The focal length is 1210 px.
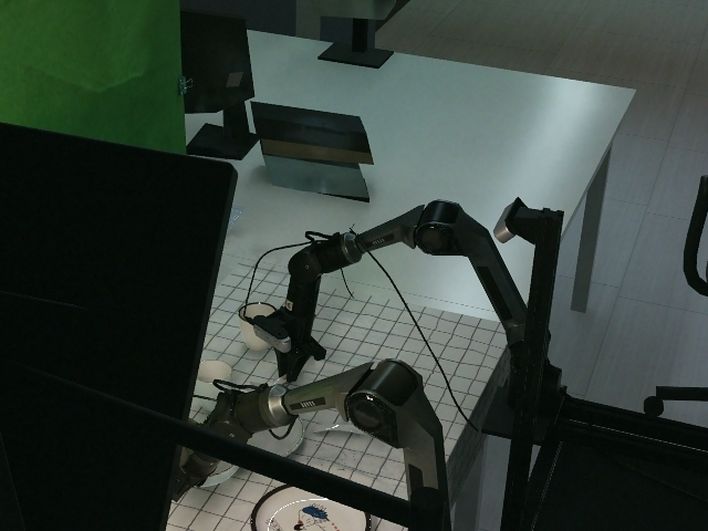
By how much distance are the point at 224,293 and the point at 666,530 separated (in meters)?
1.01

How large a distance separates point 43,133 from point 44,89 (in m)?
0.86

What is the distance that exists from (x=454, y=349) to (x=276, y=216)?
659mm

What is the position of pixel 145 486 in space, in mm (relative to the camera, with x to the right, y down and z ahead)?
(-169, 178, 979)

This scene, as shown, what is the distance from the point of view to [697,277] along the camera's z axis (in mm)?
3203

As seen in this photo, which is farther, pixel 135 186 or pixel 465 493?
pixel 465 493

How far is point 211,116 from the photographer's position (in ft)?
10.91

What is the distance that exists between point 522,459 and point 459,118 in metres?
1.66

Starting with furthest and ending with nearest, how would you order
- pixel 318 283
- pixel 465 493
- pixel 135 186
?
pixel 465 493 → pixel 318 283 → pixel 135 186

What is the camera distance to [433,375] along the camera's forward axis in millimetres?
2276

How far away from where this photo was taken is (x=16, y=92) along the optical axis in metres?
1.77

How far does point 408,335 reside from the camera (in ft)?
7.85

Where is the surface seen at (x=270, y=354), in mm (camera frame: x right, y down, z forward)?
(-160, 171, 2321)

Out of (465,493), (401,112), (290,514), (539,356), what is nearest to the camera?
(539,356)

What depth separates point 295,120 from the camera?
288.1cm

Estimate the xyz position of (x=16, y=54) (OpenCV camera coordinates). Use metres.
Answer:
(-0.489, -0.305, 1.750)

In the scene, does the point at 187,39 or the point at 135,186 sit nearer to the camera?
the point at 135,186

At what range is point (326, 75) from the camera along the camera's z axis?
362.8cm

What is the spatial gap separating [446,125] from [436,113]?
8.8 cm

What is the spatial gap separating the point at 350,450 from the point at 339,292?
0.53 m

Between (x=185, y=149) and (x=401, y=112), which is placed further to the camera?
(x=401, y=112)

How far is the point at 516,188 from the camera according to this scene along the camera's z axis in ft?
9.83

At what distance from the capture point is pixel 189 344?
99.1 cm
